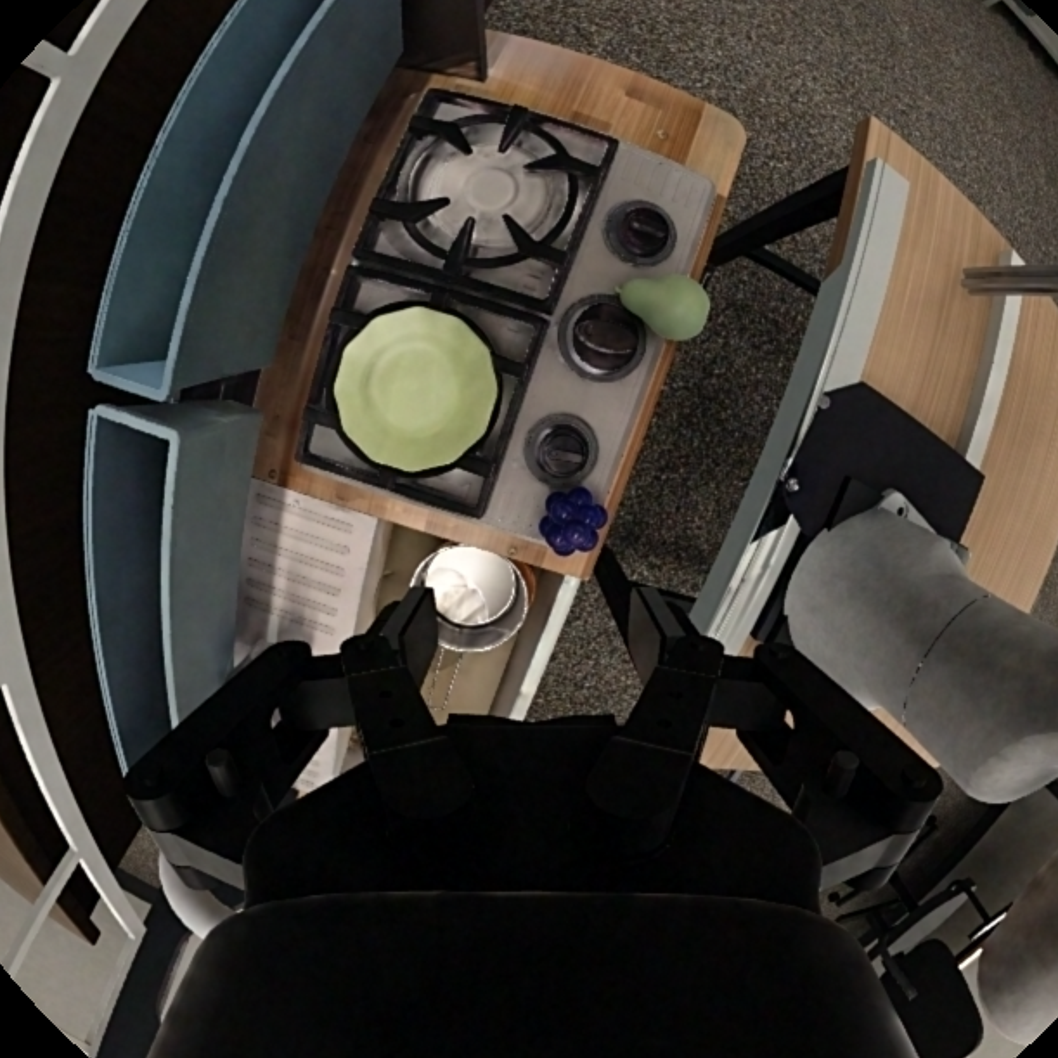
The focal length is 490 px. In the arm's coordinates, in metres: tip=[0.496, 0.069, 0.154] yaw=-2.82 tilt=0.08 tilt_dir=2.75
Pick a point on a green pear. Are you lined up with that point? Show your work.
Green pear: at (681, 295)
Spot straight below the gripper: (518, 487)
Offset right in the picture ~ 0.093 m
Offset up in the picture ~ 0.126 m
Picture right, in the arm's axes = (cos(yaw), sin(yaw)) = (cos(-2.82), sin(-2.82)) = (-0.949, -0.316)
Picture up, in the arm's axes = (-sin(yaw), cos(yaw)) = (0.316, -0.949)
Move = offset right * picture right + offset up * picture up = 0.093 * (-0.949, -0.316) + 0.126 * (0.316, -0.949) = (-0.048, -0.149) m
Goal = tip + move = (0.496, 0.069) + (-0.048, -0.149) = (0.448, -0.080) m
Distance to move = sqrt((-0.048)**2 + (-0.149)**2) = 0.157 m
Lined up (within 0.02 m)? 0.157 >= 0.02, so no
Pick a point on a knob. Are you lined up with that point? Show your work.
Knob: at (610, 329)
Spot straight below the gripper: (518, 487)
Offset right in the picture ~ 0.055 m
Offset up in the picture ~ 0.104 m
Picture right, in the arm's axes = (cos(yaw), sin(yaw)) = (cos(-2.82), sin(-2.82)) = (-0.949, -0.316)
Picture up, in the arm's axes = (-sin(yaw), cos(yaw)) = (0.316, -0.949)
Move = offset right * picture right + offset up * picture up = 0.055 * (-0.949, -0.316) + 0.104 * (0.316, -0.949) = (-0.019, -0.116) m
Goal = tip + move = (0.496, 0.069) + (-0.019, -0.116) = (0.477, -0.047) m
Distance to move = sqrt((-0.019)**2 + (-0.116)**2) = 0.118 m
Lined up (within 0.02 m)? 0.118 >= 0.02, so no
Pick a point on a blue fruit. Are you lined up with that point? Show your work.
Blue fruit: at (577, 511)
Spot straight below the gripper: (518, 487)
Offset right in the picture ~ 0.037 m
Offset up in the picture ~ -0.010 m
Picture right, in the arm's axes = (cos(yaw), sin(yaw)) = (cos(-2.82), sin(-2.82)) = (-0.949, -0.316)
Picture up, in the arm's axes = (-sin(yaw), cos(yaw)) = (0.316, -0.949)
Move = offset right * picture right + offset up * picture up = 0.037 * (-0.949, -0.316) + (-0.010) * (0.316, -0.949) = (-0.038, -0.002) m
Goal = tip + move = (0.496, 0.069) + (-0.038, -0.002) = (0.458, 0.067) m
Distance to move = sqrt((-0.038)**2 + (-0.002)**2) = 0.038 m
Lined up (within 0.02 m)? 0.038 >= 0.02, so no
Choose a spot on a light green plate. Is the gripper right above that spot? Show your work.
Light green plate: at (444, 390)
Spot straight below the gripper: (518, 487)
Offset right in the picture ~ -0.045 m
Offset up in the picture ~ 0.065 m
Picture right, in the arm's axes = (cos(yaw), sin(yaw)) = (cos(-2.82), sin(-2.82)) = (-0.949, -0.316)
Picture up, in the arm's axes = (-sin(yaw), cos(yaw)) = (0.316, -0.949)
Move = offset right * picture right + offset up * picture up = -0.045 * (-0.949, -0.316) + 0.065 * (0.316, -0.949) = (0.063, -0.047) m
Goal = tip + move = (0.496, 0.069) + (0.063, -0.047) = (0.559, 0.022) m
Distance to move = sqrt(0.063**2 + (-0.047)**2) = 0.079 m
Lined up (within 0.02 m)? 0.079 >= 0.02, so no
